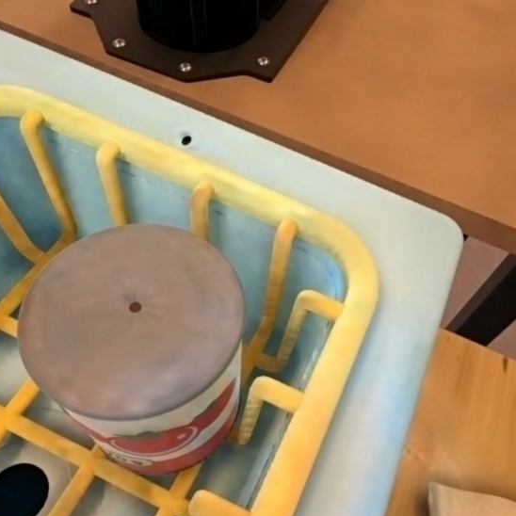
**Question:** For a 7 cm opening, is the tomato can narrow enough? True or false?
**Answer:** True

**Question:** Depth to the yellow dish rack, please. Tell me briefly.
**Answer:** Roughly 13.1 cm.

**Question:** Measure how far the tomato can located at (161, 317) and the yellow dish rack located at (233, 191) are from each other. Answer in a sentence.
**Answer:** The distance is about 4.5 cm.

